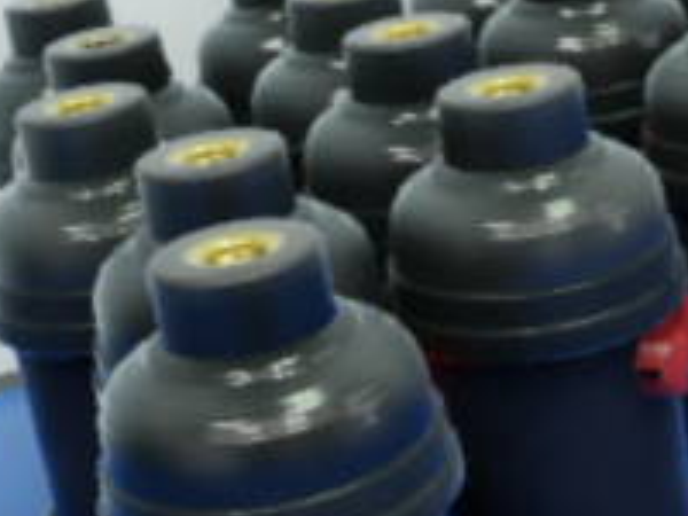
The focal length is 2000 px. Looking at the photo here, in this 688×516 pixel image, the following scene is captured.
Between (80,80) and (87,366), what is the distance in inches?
2.24

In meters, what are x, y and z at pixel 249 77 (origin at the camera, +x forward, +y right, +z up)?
(0.371, -0.017, 0.033)

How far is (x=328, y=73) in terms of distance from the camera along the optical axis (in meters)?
0.331

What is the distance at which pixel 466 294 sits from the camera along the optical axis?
10.03 inches

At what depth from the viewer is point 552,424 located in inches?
10.21

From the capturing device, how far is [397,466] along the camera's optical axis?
8.33 inches

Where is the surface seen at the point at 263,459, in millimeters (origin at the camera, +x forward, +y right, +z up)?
(206, -8, -21)

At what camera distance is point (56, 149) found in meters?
0.286

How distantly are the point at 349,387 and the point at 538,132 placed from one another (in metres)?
0.059

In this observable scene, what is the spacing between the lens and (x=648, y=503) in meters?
0.267

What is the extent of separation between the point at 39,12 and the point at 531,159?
0.454 feet

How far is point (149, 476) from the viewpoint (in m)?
0.211

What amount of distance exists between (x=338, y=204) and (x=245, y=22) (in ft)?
0.286

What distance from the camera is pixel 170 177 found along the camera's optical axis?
0.249m

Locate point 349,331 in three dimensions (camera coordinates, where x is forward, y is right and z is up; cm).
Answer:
(21.6, 0.1, -0.8)

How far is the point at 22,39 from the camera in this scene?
0.368 meters
